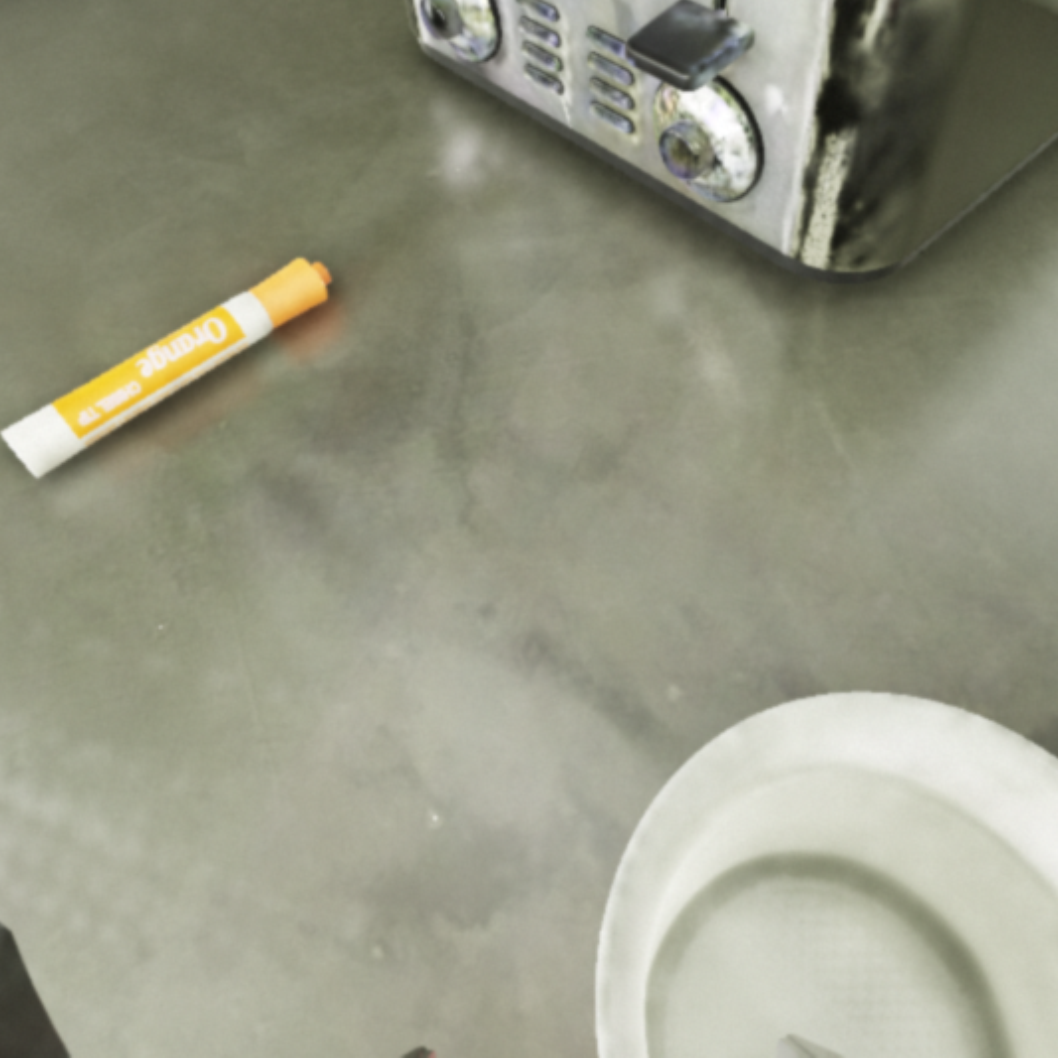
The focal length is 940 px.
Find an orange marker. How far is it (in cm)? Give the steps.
Position in the image: (153, 370)
Endpoints: (127, 360), (152, 404)
Apparent size = sqrt((152 - 127)^2 + (404 - 360)^2) = 51 px
Actual size: about 1.7 cm
Depth = focal length * actual size / apparent size = 940 * 1.7 / 51 = 31.3 cm
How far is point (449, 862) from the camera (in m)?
0.235
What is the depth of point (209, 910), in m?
0.230
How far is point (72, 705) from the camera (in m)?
0.264
